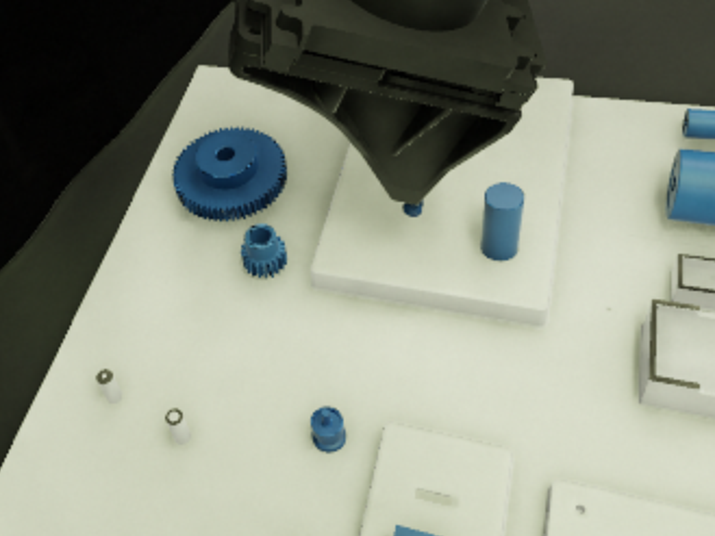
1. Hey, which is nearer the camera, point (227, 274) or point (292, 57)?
Point (292, 57).
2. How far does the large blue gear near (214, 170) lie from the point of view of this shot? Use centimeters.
45.6 cm.
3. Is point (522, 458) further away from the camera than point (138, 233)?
Nope.
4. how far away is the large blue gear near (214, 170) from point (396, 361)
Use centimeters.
13.8 cm.
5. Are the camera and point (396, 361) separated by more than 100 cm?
Nope.
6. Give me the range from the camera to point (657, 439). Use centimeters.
38.4 cm.
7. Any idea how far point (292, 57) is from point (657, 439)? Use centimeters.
22.3 cm.
